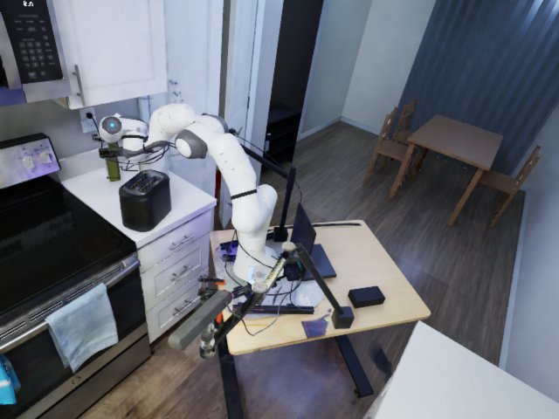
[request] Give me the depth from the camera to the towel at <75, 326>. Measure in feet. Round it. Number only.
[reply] 4
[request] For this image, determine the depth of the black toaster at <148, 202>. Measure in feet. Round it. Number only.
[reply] 5
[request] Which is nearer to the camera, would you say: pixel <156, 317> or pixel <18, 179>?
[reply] pixel <18, 179>
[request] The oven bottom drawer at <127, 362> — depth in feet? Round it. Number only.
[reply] 6
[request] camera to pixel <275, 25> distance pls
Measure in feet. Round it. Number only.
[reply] 8
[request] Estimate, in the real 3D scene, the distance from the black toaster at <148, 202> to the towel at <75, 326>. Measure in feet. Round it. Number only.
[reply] 2
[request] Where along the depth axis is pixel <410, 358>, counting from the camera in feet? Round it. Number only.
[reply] 4
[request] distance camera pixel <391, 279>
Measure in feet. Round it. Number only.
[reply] 5
